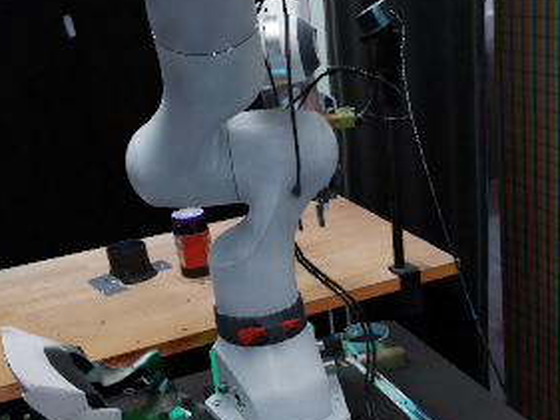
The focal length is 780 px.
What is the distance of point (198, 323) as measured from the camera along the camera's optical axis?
4.663 ft

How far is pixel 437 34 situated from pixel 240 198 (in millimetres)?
725

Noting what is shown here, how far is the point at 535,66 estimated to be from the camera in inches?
60.81

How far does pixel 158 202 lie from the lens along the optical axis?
98.5cm

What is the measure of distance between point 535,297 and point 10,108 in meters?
1.293

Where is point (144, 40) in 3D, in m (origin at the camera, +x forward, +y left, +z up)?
(2.095, 0.328, 0.415)

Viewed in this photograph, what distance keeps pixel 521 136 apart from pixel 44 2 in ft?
3.686

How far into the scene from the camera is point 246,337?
98.4cm

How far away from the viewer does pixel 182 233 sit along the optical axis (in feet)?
5.263

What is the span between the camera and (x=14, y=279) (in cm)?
176.9

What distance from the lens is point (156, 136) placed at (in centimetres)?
94.4

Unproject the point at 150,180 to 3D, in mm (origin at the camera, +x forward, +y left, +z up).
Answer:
(961, 148, 32)

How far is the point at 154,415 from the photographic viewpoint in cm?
109.9

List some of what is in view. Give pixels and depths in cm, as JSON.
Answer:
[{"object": "black holder", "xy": [136, 257], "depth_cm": 165.5}, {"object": "curved shell", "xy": [56, 369], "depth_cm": 99.3}]
